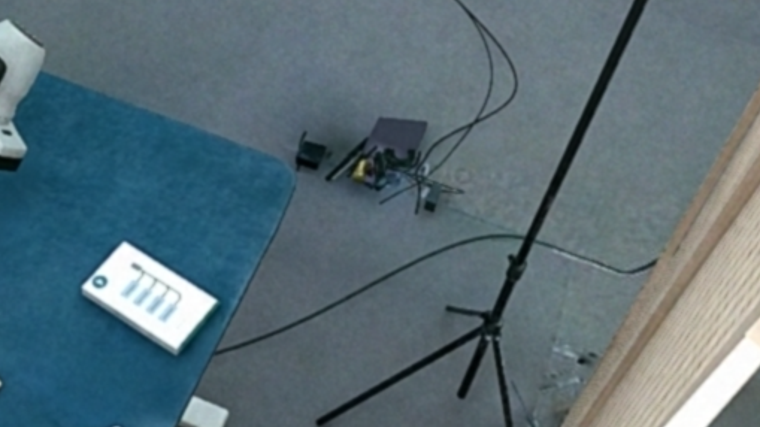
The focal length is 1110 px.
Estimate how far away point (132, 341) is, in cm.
174.7
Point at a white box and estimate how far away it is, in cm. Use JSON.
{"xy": [133, 294], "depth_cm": 177.3}
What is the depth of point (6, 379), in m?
1.687
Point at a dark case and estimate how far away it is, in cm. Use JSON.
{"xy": [384, 136], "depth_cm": 297.2}
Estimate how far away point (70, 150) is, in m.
1.959
